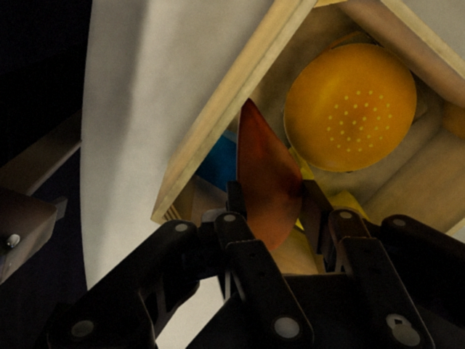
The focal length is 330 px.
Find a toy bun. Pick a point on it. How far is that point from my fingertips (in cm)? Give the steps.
Where the fingertips would meet: at (268, 194), depth ≈ 17.2 cm
Toy bun: at (362, 96), depth ≈ 16.0 cm
Forward = object depth − fingertip depth = 16.0 − 17.2 = -1.2 cm
Right of the fingertips ≈ 4.5 cm
Down from the fingertips ≈ -4.9 cm
Distance = √(forward² + right² + down²) = √((-1.2)² + 4.5² + (-4.9)²) = 6.8 cm
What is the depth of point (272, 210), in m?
0.163
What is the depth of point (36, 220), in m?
0.131
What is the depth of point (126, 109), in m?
0.193
